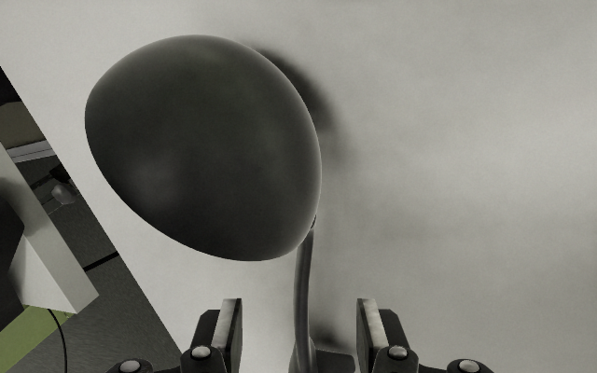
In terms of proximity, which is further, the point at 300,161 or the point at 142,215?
the point at 300,161

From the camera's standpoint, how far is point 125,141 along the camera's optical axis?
155 mm

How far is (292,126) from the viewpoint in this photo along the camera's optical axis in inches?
6.84

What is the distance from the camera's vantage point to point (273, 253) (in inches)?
6.90

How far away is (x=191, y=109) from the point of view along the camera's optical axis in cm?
15.6

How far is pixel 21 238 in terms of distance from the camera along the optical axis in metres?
0.421

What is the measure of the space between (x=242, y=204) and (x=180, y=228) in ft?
0.062

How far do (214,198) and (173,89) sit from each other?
0.110ft

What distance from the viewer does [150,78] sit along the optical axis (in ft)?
0.533

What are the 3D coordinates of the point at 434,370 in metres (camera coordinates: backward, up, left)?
(-0.159, -0.053, -0.039)

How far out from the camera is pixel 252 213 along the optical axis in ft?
0.530

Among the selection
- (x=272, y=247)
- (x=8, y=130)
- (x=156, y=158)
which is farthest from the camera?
(x=8, y=130)

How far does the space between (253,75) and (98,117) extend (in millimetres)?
48

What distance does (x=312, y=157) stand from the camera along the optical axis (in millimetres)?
183

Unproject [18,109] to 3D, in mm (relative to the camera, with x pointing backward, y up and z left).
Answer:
(-960, 134, 486)

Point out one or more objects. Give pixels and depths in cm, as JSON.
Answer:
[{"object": "black ladle", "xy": [258, 158], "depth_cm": 16.1}]

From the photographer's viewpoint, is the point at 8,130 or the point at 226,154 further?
the point at 8,130

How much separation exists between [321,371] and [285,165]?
15.4 cm
